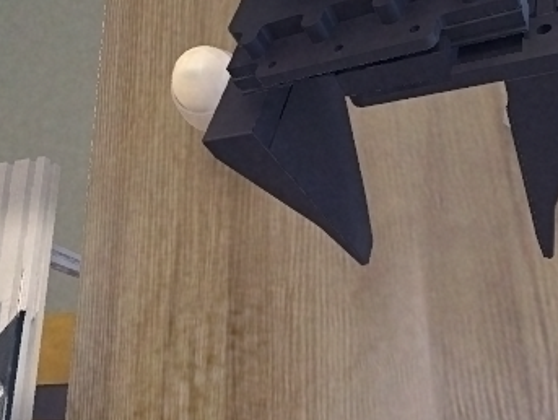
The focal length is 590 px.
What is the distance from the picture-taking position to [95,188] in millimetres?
433

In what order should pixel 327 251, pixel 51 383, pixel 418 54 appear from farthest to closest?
1. pixel 51 383
2. pixel 327 251
3. pixel 418 54

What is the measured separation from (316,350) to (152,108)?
8.49 inches

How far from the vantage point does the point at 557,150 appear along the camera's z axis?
0.15m

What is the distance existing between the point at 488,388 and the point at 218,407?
15.6 centimetres

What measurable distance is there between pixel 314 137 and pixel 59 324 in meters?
0.94

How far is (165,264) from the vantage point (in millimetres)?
398

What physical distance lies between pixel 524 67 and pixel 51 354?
1.03 meters

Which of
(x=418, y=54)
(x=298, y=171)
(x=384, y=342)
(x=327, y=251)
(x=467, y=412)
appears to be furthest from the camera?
(x=327, y=251)

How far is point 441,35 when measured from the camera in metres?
0.14

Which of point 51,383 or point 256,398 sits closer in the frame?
point 256,398

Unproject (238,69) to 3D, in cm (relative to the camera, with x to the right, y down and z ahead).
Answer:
(-1.1, -4.0, 16.8)

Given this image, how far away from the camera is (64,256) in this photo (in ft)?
2.23

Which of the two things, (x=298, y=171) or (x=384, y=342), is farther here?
(x=384, y=342)

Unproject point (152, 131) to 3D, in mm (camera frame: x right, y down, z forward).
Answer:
(-92, -57, 436)

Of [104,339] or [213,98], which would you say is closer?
[213,98]

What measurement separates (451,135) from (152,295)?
0.22 metres

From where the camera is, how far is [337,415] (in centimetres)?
33.6

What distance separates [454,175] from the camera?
36.3cm

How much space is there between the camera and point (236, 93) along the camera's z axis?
195 mm

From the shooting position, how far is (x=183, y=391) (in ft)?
1.20

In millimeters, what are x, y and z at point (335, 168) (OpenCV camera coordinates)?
(21, -15, 213)

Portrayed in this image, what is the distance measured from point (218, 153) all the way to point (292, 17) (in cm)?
5.2
